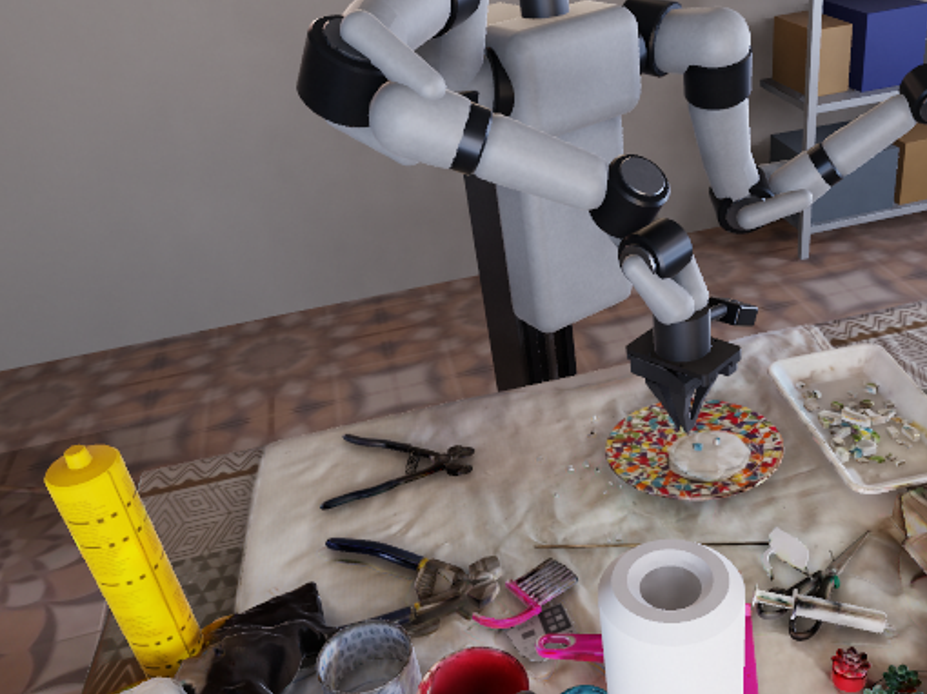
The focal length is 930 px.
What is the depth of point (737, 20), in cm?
115.5
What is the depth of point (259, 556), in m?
1.027
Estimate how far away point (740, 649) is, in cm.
62.2
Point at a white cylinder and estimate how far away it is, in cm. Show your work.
Position in the image: (695, 687)
Edge pixels: (607, 684), (743, 684)
Span in pixels = 743 - 607 = 136 px
Real span ~ 9.3 cm
Depth = focal length * real span / span in pixels = 930 * 9.3 / 136 = 63.6 cm
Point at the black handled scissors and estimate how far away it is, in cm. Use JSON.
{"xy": [846, 556], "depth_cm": 92.9}
